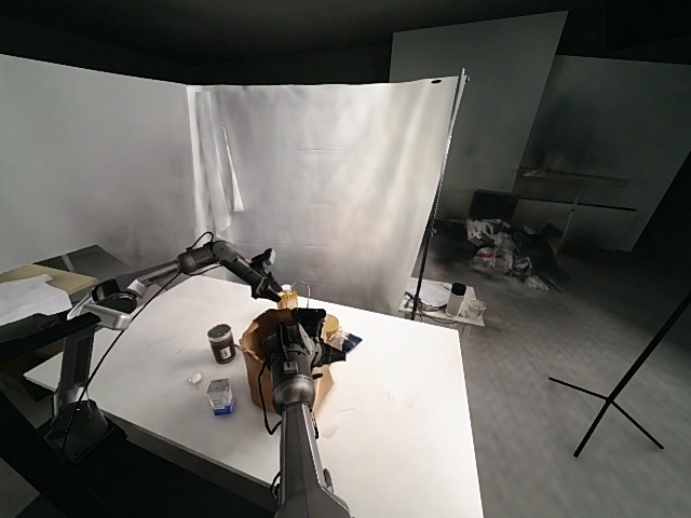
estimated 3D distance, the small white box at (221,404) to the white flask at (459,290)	1.1 m
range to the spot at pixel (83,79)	1.0 m
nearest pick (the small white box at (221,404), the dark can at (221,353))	the small white box
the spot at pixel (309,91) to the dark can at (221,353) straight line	1.2 m
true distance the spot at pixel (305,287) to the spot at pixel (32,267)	1.6 m
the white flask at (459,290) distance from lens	1.3 m
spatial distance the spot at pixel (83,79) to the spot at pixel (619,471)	3.0 m
